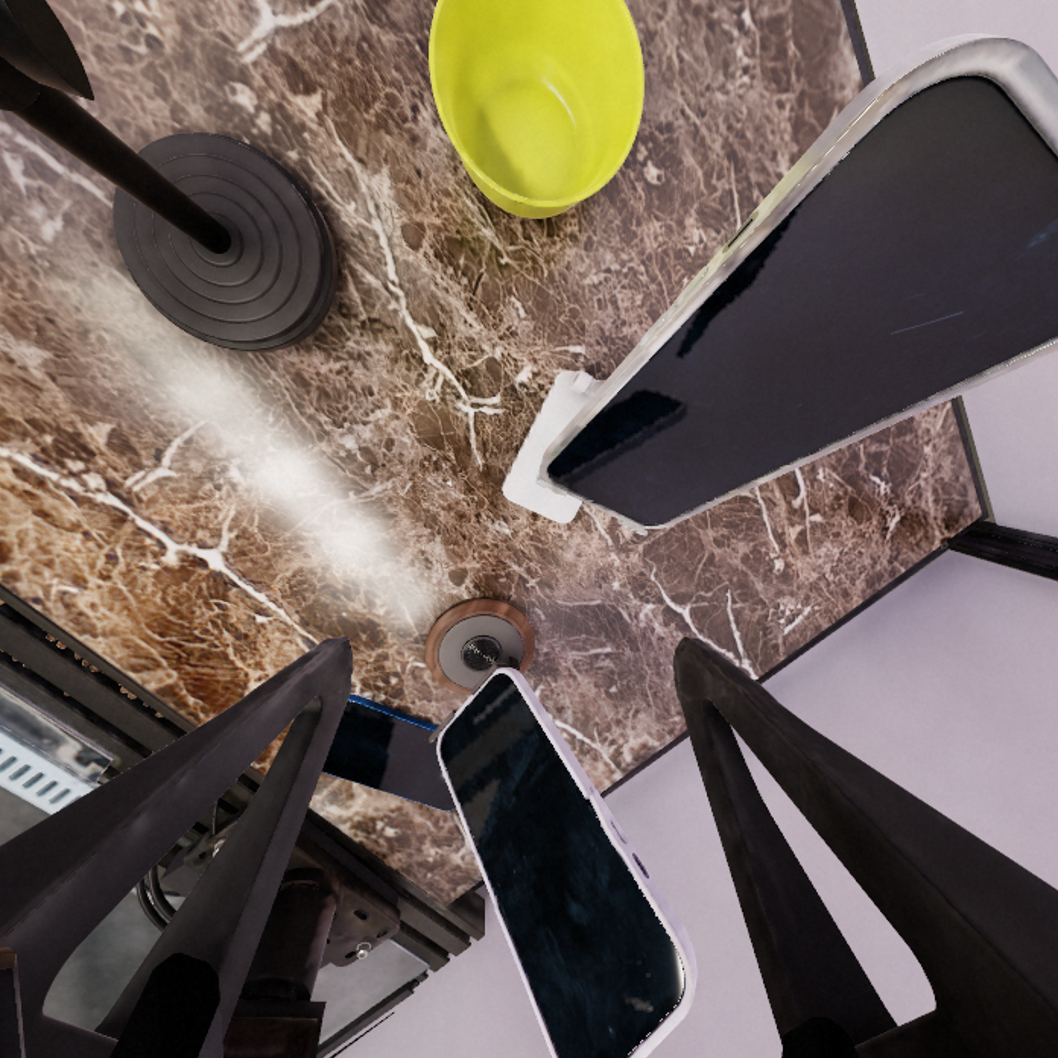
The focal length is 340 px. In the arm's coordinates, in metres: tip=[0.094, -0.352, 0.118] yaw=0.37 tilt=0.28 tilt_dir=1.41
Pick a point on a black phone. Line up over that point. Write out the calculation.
Black phone: at (541, 829)
Where the gripper would land: (486, 498)
Error right in the image ≈ 0.022 m
Error up in the image ≈ -0.144 m
Image right, in the arm's axes = (cos(yaw), sin(yaw)) = (cos(0.37), sin(0.37)) = (0.932, 0.362)
Image up, in the arm's axes = (-sin(yaw), cos(yaw)) = (-0.362, 0.932)
Move = error right × image right + error up × image up = 0.022 × (0.932, 0.362) + (-0.144) × (-0.362, 0.932) = (0.073, -0.126) m
Target = tip + move = (0.094, -0.352) + (0.073, -0.126) = (0.167, -0.478) m
Distance to move = √(0.073² + (-0.126)²) = 0.146 m
Lined up to begin with (within 0.02 m)? 0.146 ≥ 0.02, so no
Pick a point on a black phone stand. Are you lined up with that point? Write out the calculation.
Black phone stand: at (205, 202)
Where the gripper would land: (486, 498)
Error right in the image ≈ -0.155 m
Error up in the image ≈ 0.179 m
Image right, in the arm's axes = (cos(yaw), sin(yaw)) = (cos(0.37), sin(0.37)) = (0.932, 0.362)
Image up, in the arm's axes = (-sin(yaw), cos(yaw)) = (-0.362, 0.932)
Move = error right × image right + error up × image up = -0.155 × (0.932, 0.362) + 0.179 × (-0.362, 0.932) = (-0.209, 0.111) m
Target = tip + move = (0.094, -0.352) + (-0.209, 0.111) = (-0.115, -0.241) m
Distance to move = √((-0.209)² + 0.111²) = 0.237 m
Lined up (within 0.02 m)? 0.237 ≥ 0.02, so no
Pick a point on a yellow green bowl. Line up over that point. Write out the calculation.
Yellow green bowl: at (555, 70)
Where the gripper would land: (486, 498)
Error right in the image ≈ 0.044 m
Error up in the image ≈ 0.272 m
Image right, in the arm's axes = (cos(yaw), sin(yaw)) = (cos(0.37), sin(0.37)) = (0.932, 0.362)
Image up, in the arm's axes = (-sin(yaw), cos(yaw)) = (-0.362, 0.932)
Move = error right × image right + error up × image up = 0.044 × (0.932, 0.362) + 0.272 × (-0.362, 0.932) = (-0.057, 0.269) m
Target = tip + move = (0.094, -0.352) + (-0.057, 0.269) = (0.037, -0.083) m
Distance to move = √((-0.057)² + 0.269²) = 0.275 m
Lined up to begin with (within 0.02 m)? 0.275 ≥ 0.02, so no
